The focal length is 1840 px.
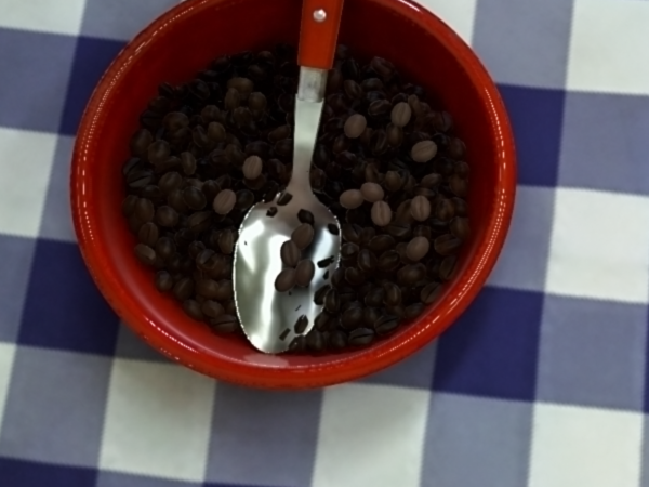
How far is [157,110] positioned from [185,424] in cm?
12.1

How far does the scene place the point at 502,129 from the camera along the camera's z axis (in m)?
0.675

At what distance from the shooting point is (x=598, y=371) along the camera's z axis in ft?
2.305

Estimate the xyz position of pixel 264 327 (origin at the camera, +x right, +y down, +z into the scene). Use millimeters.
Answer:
(-23, 32, 701)

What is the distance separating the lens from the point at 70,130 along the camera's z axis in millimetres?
747

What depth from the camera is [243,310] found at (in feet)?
2.302

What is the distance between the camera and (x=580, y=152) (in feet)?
2.392

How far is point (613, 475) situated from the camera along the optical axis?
69.1 centimetres

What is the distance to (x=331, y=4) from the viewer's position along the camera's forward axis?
0.689m

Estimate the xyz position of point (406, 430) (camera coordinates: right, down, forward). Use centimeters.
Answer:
(3.1, 7.1, 70.2)

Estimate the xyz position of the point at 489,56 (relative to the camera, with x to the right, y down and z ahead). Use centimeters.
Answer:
(6.7, -7.6, 74.4)

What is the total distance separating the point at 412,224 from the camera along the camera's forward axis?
2.303ft

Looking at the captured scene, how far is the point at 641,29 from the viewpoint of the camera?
0.743 m
